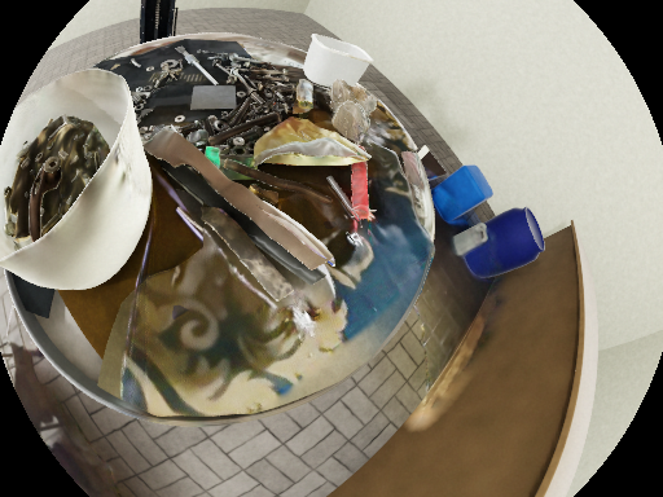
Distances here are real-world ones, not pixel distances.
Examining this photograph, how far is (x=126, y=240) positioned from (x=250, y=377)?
5.11 inches

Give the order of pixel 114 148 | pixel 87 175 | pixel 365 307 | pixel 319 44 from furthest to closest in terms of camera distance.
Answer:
pixel 319 44
pixel 365 307
pixel 87 175
pixel 114 148

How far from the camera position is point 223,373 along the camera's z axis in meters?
0.141

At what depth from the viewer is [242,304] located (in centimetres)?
17.3

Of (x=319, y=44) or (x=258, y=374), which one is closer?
(x=258, y=374)

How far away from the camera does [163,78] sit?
220 mm

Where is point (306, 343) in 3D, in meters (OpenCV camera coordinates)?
(-0.019, 0.073, 0.172)

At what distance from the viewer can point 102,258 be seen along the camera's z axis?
0.097m

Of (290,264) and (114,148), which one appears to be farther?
(290,264)

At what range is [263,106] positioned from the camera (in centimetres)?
25.6

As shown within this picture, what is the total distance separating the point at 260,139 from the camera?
0.225 meters

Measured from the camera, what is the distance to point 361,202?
232 millimetres

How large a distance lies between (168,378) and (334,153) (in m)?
0.244

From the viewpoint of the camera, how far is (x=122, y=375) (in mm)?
106

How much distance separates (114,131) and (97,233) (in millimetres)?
131

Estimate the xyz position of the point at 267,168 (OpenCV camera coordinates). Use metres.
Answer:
(-0.066, -0.082, 0.232)

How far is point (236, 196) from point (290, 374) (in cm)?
13.9
